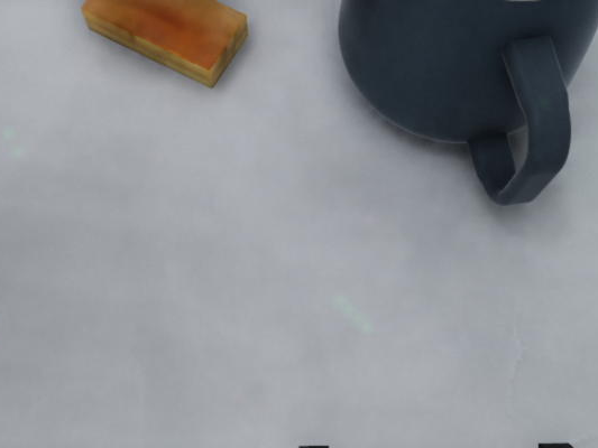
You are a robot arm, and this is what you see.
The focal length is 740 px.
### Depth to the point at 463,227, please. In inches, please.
around 10.8 in

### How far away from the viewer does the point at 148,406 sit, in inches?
around 9.9 in

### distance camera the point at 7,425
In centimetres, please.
around 24.7 cm

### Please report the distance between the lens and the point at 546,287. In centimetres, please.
around 26.8 cm

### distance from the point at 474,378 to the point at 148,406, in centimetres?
around 11.2 cm

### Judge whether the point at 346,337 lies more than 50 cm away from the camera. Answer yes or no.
no

